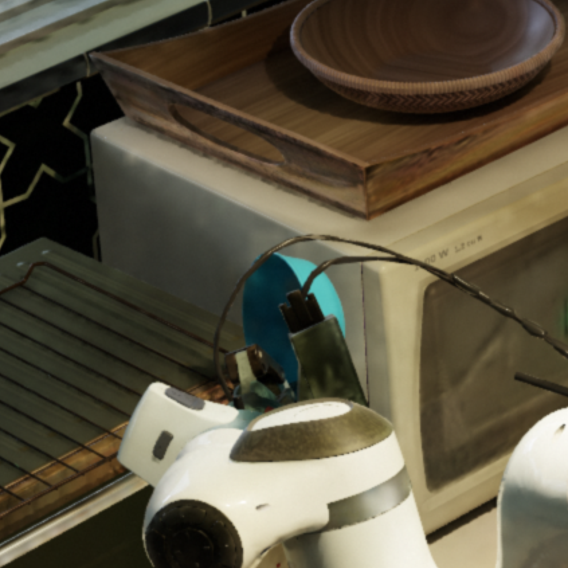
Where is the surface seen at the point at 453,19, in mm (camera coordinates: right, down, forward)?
(159, -249, 2897)

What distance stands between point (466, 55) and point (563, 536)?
1.049 meters

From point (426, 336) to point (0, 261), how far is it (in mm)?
388

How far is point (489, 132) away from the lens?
8.757 feet

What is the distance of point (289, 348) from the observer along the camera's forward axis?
2416mm

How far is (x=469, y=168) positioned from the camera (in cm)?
268.3

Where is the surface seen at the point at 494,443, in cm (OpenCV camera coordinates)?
(18.6, 14.1, 271.8)

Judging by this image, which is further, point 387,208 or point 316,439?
point 387,208

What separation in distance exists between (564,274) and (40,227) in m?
0.528

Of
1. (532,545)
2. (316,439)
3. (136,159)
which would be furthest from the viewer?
(136,159)

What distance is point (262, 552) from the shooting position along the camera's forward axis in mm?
2053

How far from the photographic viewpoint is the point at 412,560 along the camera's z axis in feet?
6.812

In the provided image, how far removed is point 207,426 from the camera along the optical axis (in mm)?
2171

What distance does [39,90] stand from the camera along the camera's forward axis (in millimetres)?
2863

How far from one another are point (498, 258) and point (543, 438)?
74.8cm

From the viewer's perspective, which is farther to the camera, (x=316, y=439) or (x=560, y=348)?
(x=560, y=348)

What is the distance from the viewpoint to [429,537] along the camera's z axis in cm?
273.8
